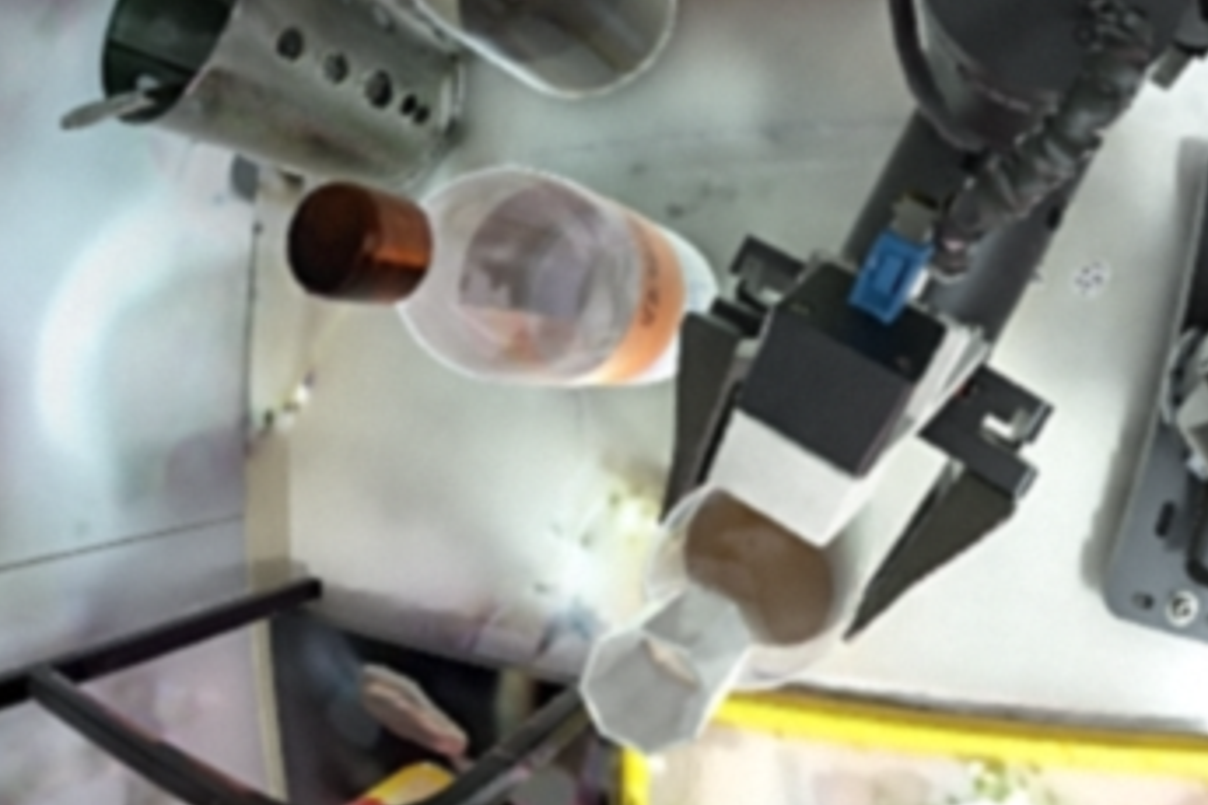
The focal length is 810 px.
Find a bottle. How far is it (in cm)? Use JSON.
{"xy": [582, 302], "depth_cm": 22.3}
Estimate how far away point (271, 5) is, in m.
0.243
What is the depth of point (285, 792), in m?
0.440
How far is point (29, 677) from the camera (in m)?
0.246
